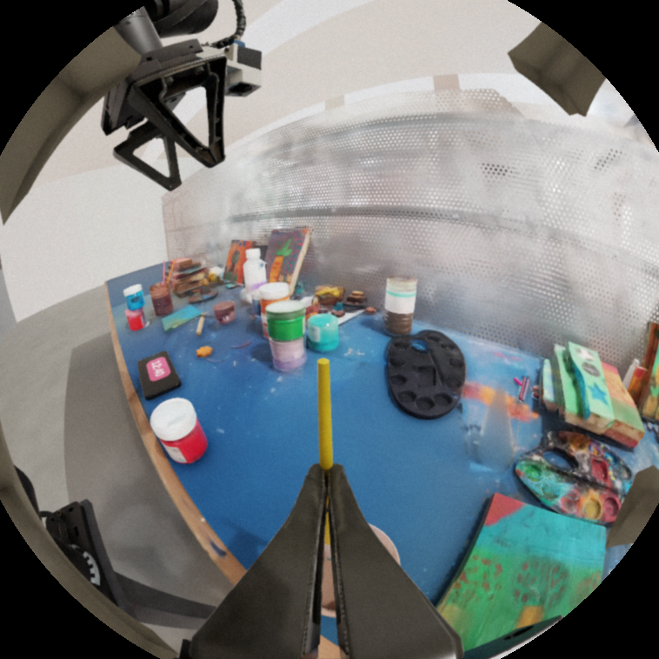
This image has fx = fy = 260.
Q: quick check: the pale pink paint jar seen at x=295, y=350 or the yellow handled paintbrush seen at x=322, y=379 closer to cam?
A: That would be the yellow handled paintbrush.
Q: quick check: the colourful paint palette seen at x=535, y=469 or the black palette seen at x=422, y=387 closer to cam?
A: That would be the colourful paint palette.
Q: quick check: the spot at x=514, y=368 or the green rectangular block seen at x=570, y=407 closer to cam?
A: That would be the green rectangular block seen at x=570, y=407.
Q: quick check: the spot at x=606, y=378 or the spot at x=223, y=286 closer to cam?
A: That would be the spot at x=606, y=378.
